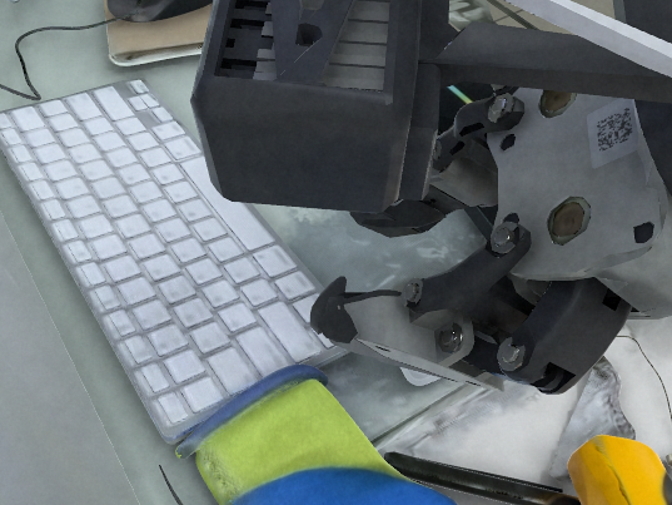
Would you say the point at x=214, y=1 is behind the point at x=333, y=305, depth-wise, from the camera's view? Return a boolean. false
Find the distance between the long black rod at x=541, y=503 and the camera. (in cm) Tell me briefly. The depth is 33.5 centimetres.
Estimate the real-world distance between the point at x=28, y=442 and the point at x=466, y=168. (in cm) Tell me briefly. roughly 18.7 centimetres
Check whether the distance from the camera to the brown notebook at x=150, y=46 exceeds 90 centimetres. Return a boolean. false
